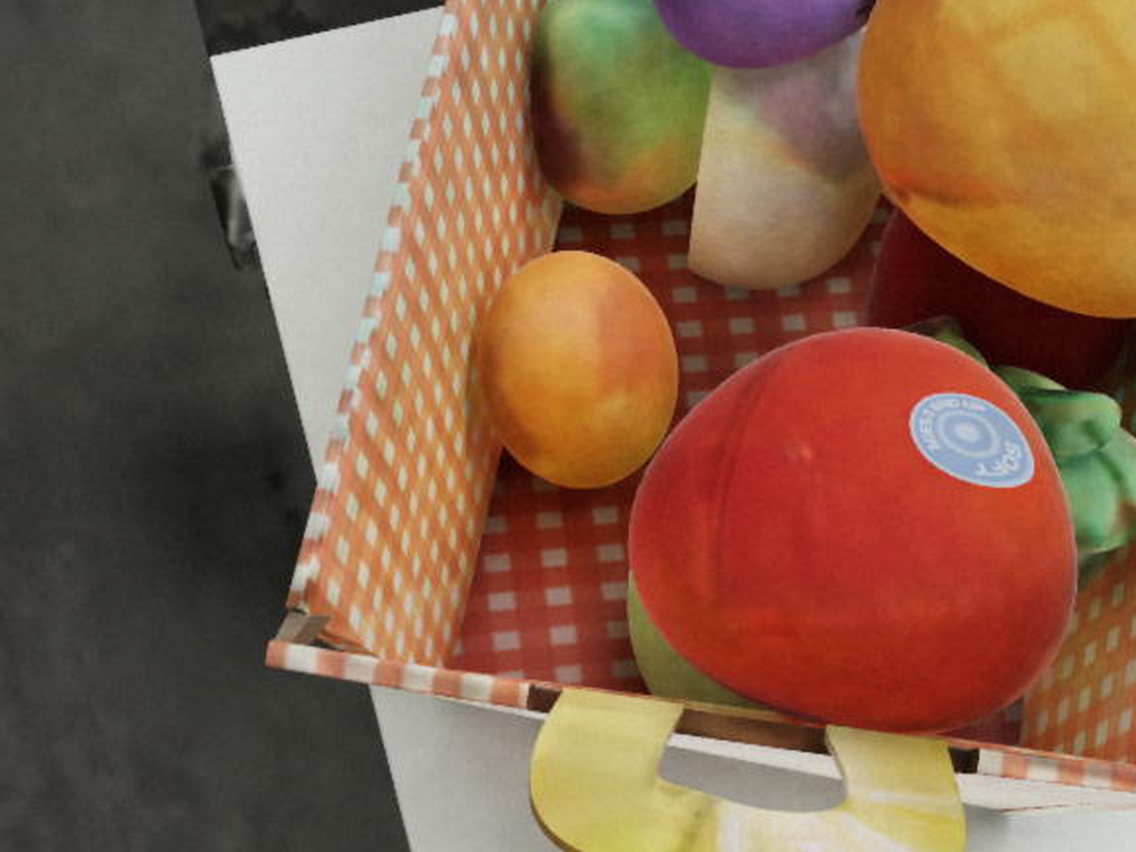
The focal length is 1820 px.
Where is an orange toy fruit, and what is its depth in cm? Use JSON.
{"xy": [567, 322], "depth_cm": 39.1}
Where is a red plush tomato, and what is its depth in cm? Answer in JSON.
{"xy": [819, 474], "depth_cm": 31.2}
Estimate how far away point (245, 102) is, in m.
0.49
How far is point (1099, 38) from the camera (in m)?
0.32
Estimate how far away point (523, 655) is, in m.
0.42
